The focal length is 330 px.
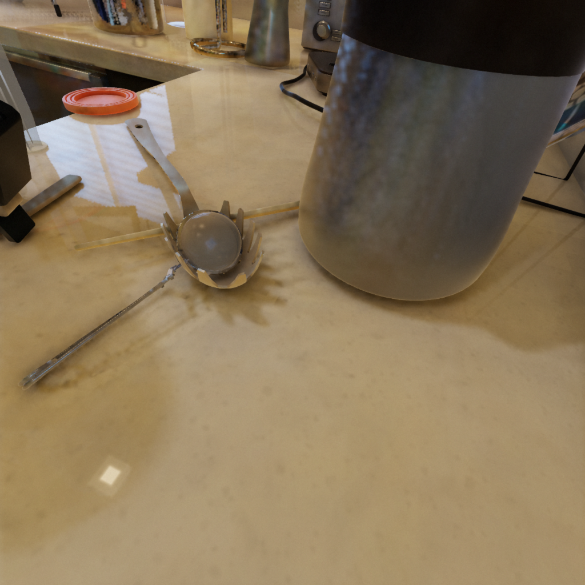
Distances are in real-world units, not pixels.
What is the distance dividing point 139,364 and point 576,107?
0.348 meters

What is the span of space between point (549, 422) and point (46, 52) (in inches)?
42.09

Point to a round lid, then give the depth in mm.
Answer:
[113, 95], 473 mm

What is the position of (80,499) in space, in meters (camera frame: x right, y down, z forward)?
(-0.090, 0.088, 0.139)

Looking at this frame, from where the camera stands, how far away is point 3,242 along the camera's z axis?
244mm

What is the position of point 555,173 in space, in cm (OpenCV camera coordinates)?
(34.5, -15.7, 43.1)

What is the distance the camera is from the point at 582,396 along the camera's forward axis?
0.197m

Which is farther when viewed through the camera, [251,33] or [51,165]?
[251,33]

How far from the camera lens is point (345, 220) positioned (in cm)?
20.5

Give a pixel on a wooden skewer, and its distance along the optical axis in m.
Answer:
(138, 236), 0.229 m

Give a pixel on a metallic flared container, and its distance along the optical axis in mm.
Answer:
(266,33), 647 mm

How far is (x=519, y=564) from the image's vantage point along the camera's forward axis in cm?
13.7

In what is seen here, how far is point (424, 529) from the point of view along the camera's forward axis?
0.143 meters

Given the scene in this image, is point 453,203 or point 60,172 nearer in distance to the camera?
point 453,203

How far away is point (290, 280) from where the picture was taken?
9.61 inches

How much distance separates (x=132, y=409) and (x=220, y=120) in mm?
411

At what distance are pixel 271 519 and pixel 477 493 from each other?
0.097 meters

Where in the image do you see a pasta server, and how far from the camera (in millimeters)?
[248, 260], 232 millimeters

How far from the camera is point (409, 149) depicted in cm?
16.7

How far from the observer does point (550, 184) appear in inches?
15.98

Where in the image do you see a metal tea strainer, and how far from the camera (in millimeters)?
[220, 251], 213 millimeters

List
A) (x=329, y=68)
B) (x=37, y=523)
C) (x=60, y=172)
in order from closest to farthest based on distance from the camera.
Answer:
(x=37, y=523) → (x=60, y=172) → (x=329, y=68)
